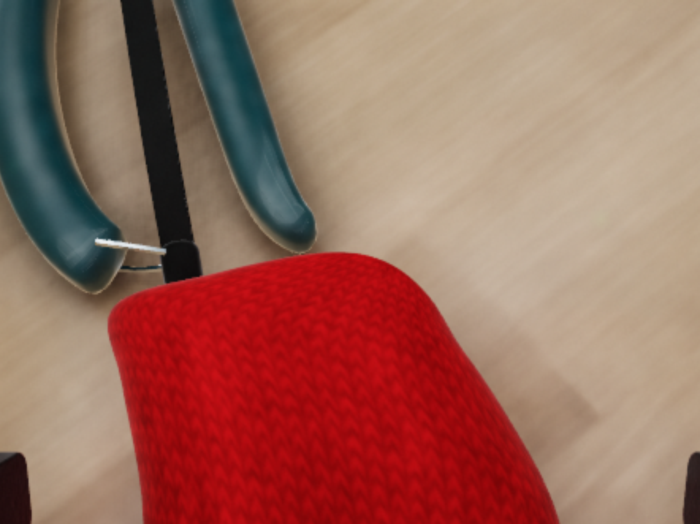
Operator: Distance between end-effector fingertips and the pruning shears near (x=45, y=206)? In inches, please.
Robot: 3.3
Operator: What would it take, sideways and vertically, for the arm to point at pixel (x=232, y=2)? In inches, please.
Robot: left: 1.0 / up: 2.6
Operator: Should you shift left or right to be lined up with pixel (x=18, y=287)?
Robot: left
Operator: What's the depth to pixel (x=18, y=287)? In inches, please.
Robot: 6.5
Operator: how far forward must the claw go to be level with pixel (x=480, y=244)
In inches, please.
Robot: 2.6
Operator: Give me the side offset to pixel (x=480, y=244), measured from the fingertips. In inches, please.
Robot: right: 0.9
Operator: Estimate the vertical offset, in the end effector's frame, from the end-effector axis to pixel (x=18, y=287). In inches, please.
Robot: up: 0.5
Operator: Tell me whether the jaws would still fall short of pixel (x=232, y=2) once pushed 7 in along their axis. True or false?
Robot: false
